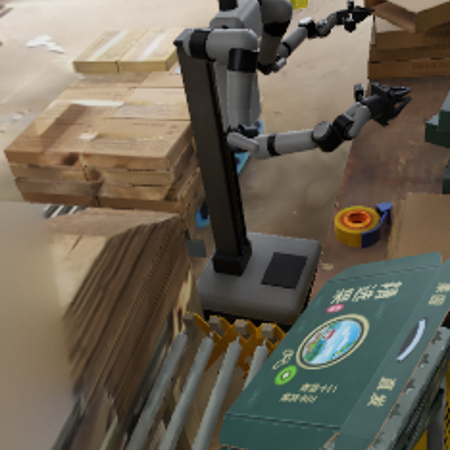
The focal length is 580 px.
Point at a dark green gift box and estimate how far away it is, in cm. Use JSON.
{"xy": [364, 356], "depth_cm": 105.0}
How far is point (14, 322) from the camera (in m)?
1.479
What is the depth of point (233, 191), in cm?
229.0
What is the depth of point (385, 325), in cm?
109.0
